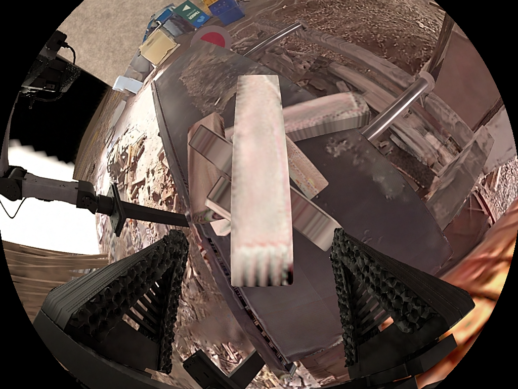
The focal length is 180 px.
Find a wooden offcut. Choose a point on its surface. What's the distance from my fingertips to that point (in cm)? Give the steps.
Where the fingertips would meet: pixel (258, 240), depth ~ 9.6 cm
Wooden offcut: pixel (259, 134), depth ~ 16.4 cm
Forward = object depth - fingertip depth = 16.4 - 9.6 = 6.8 cm
Right of the fingertips ~ 0.1 cm
Down from the fingertips ~ -8.2 cm
Straight-line distance = sqrt(forward**2 + right**2 + down**2) = sqrt(6.8**2 + 0.1**2 + (-8.2)**2) = 10.7 cm
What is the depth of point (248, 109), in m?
0.173
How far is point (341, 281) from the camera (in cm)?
7.7
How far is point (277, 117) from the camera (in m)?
0.170
